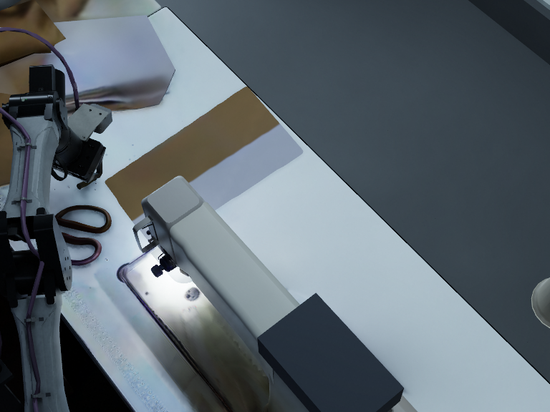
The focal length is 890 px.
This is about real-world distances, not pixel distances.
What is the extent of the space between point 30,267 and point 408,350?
2.037 feet

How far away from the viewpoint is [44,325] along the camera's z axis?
1.218m

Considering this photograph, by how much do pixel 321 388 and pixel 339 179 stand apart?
1.906ft

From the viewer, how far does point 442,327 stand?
1473mm

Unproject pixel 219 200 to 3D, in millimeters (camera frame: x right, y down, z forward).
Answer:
(-100, -10, 1601)

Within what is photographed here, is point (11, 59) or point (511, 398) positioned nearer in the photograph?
point (511, 398)

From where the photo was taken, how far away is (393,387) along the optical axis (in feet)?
3.655

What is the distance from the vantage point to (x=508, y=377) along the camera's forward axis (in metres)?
1.428

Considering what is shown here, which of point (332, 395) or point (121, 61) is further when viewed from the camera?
point (121, 61)

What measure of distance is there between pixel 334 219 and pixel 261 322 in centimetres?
40.2

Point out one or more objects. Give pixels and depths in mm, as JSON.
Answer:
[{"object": "sewing machine", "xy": [215, 306], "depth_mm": 1320}, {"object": "dark red handled scissors", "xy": [69, 225], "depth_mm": 1573}]

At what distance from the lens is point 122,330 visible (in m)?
1.483

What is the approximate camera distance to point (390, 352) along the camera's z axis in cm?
145.3

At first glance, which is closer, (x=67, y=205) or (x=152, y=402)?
(x=152, y=402)

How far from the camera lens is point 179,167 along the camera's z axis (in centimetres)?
163.9

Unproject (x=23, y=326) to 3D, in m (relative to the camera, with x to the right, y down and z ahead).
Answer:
(-0.344, 0.165, 1.217)

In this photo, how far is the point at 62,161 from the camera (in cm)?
140.6

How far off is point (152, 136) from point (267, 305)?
0.564 metres
